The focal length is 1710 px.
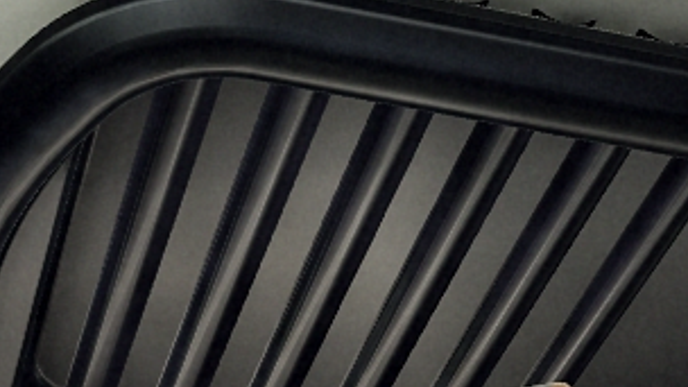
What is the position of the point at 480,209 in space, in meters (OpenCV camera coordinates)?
(0.024, 0.003, 0.297)

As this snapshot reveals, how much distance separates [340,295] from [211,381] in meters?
0.037

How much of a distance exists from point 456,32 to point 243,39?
0.095 ft

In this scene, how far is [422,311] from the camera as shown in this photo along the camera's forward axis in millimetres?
318

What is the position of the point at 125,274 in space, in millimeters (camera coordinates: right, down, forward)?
(-39, 15, 306)

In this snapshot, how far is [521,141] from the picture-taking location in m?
0.285

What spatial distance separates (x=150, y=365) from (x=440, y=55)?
0.121 m

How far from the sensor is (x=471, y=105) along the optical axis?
23.8cm

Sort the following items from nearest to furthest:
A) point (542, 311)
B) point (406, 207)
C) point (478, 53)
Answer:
point (478, 53) → point (406, 207) → point (542, 311)

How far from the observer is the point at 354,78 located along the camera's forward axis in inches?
9.18

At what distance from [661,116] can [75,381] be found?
0.140 metres

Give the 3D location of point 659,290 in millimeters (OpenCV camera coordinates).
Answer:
(58, 18, 319)

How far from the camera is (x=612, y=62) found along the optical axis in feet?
0.780

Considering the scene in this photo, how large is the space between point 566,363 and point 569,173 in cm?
5.4

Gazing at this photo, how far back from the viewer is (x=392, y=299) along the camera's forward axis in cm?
31.7

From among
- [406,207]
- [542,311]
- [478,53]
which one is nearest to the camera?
[478,53]

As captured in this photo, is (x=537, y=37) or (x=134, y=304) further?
(x=134, y=304)

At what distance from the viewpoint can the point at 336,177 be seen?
292mm

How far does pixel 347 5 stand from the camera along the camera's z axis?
228mm

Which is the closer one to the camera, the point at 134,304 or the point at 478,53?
the point at 478,53

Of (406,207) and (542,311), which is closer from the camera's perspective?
(406,207)

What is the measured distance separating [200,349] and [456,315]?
4.9 centimetres

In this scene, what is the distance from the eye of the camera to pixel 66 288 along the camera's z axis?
1.021 ft
